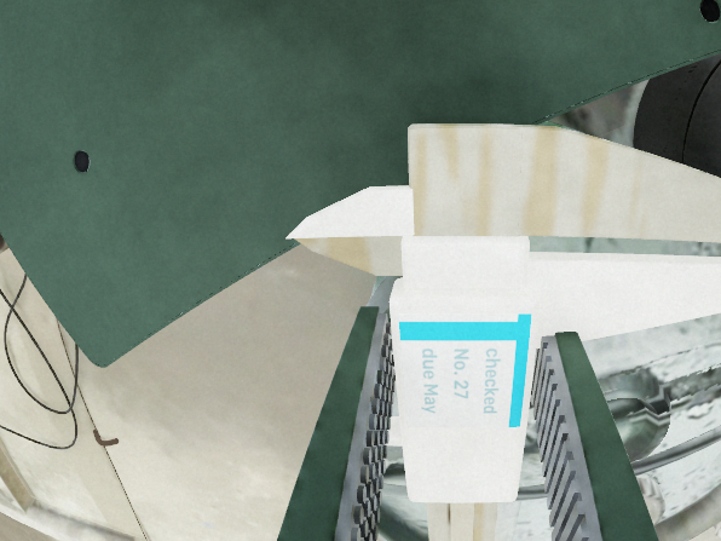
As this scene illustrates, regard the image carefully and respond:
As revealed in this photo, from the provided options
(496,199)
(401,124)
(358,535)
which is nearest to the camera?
(358,535)

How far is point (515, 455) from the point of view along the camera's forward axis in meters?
0.106

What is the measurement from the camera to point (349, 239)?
0.316 feet

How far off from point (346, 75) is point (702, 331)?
196 millimetres

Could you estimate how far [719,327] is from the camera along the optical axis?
0.164 metres

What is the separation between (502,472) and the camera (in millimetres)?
109

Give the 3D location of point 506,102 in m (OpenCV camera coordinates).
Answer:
(0.057, -0.070, 0.171)

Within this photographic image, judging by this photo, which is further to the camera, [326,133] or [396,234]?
[326,133]

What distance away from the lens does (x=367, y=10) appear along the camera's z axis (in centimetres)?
16.3

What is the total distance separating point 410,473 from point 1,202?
282 mm

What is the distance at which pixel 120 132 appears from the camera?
0.649 feet

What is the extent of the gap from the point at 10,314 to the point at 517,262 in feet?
3.083

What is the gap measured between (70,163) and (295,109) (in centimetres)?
13.1

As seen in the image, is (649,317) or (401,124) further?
(401,124)

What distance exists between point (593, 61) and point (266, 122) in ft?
0.458

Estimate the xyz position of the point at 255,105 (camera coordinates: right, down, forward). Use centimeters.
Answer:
(-4.7, -7.0, 18.6)

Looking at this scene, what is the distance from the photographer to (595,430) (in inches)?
2.70

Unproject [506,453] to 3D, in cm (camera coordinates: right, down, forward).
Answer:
(3.6, 4.7, 10.6)

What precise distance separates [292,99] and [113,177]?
10.3 centimetres

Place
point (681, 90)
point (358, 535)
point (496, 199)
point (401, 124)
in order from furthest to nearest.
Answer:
point (681, 90), point (401, 124), point (496, 199), point (358, 535)

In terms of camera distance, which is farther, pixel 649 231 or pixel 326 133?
pixel 326 133

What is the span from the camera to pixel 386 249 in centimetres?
9.6

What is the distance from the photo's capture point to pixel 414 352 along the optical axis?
0.098 m
